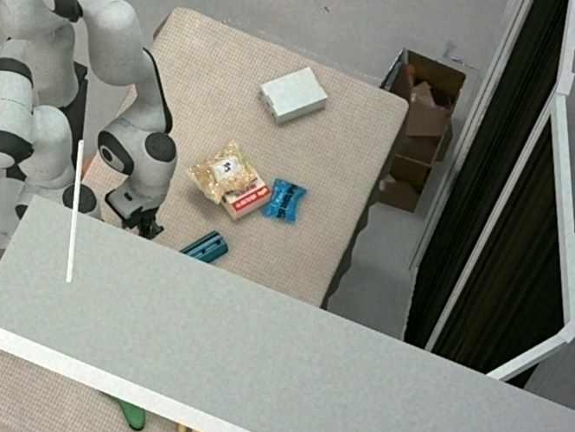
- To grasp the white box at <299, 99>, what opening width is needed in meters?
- 0.10 metres
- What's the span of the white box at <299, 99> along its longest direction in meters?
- 0.14 metres
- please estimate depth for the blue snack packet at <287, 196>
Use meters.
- 4.14 metres
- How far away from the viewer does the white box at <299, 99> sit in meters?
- 4.25 metres
